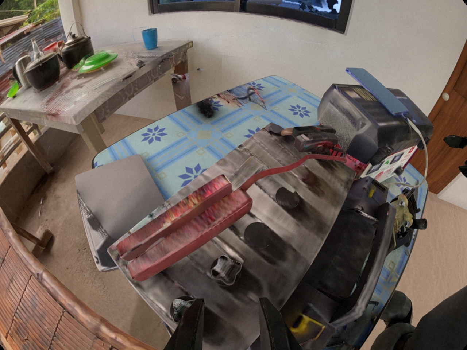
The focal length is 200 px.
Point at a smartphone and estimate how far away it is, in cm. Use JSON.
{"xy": [398, 107], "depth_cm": 30.0}
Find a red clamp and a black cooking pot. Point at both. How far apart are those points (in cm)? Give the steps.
Red clamp: at (191, 213), depth ≈ 12.9 cm
Black cooking pot: at (37, 76), depth ≈ 56.8 cm
Offset across the image ≈ 111.3 cm
Depth offset = 56.8 − 12.9 = 43.9 cm
Total distance = √(offset across the image² + depth offset²) = √(111.3² + 43.9²) = 119.6 cm
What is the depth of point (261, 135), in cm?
24.4
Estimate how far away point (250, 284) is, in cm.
13.3
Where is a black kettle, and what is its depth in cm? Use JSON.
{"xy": [70, 57], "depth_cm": 74.9}
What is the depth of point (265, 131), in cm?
25.0
